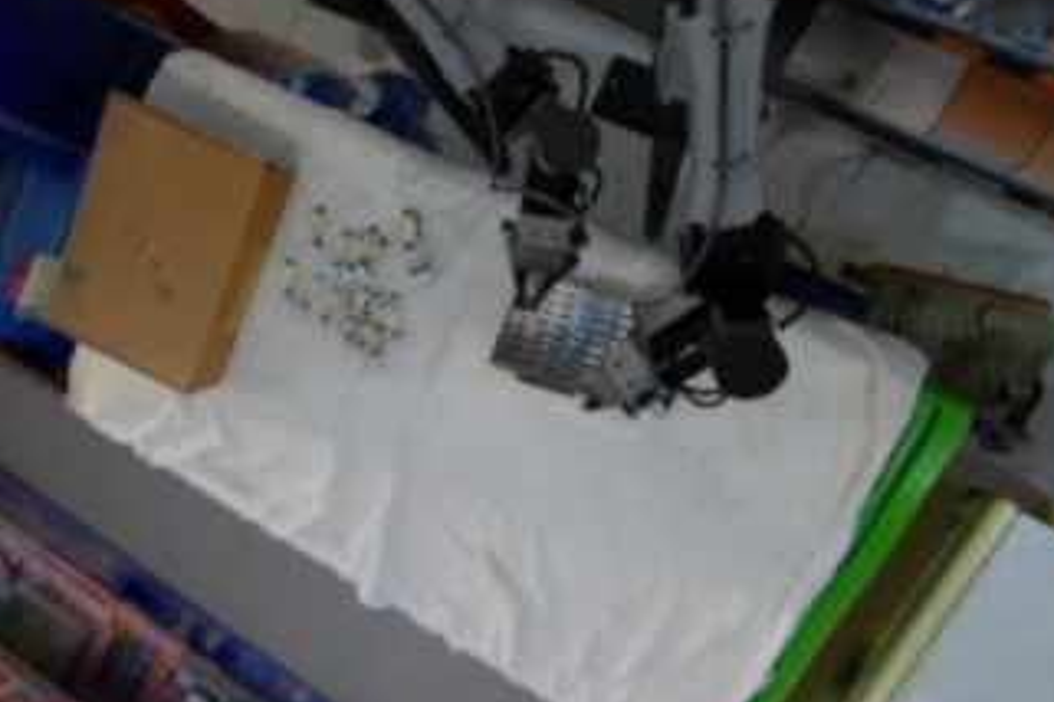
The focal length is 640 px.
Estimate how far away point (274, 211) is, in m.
0.932
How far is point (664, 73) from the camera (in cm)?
64.5
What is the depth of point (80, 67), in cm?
108.4
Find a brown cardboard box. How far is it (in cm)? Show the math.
Pixel: (208, 224)
Endpoints: (118, 363), (204, 131)
Size in pixels = √((204 - 118)² + (363 - 131)²) = 247 px
Real size ≈ 36.5 cm
Distance from the camera = focal length × real size / size in pixels = 640 × 36.5 / 247 = 94.6 cm
